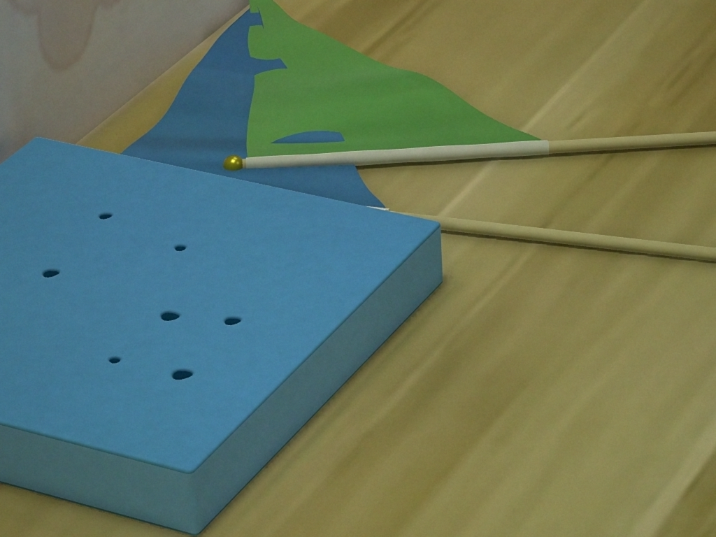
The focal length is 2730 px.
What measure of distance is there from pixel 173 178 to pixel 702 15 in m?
0.316

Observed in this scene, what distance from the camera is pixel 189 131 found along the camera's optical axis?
4.046 ft

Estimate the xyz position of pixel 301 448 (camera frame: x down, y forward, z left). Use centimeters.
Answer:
(6.6, 100.5, 2.1)

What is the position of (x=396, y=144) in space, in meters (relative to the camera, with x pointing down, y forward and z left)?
(-0.055, 1.208, -0.017)

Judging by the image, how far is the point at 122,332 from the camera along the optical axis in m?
1.030

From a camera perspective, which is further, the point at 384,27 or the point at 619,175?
the point at 384,27

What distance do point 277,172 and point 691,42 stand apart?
22.9 centimetres

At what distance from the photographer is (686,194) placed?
1161 millimetres

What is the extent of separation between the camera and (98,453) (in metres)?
0.962

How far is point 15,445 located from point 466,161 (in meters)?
0.298

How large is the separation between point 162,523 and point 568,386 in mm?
170

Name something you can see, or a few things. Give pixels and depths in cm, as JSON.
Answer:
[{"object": "blue block", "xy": [205, 336], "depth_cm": 102.4}, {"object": "green flag", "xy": [335, 101], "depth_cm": 124.6}]

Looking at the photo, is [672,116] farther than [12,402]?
Yes

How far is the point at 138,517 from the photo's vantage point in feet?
3.176

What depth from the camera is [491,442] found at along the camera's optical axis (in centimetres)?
100.1

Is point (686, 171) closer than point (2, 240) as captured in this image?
No

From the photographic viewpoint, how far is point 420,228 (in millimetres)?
1089

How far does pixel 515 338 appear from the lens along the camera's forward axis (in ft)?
3.494
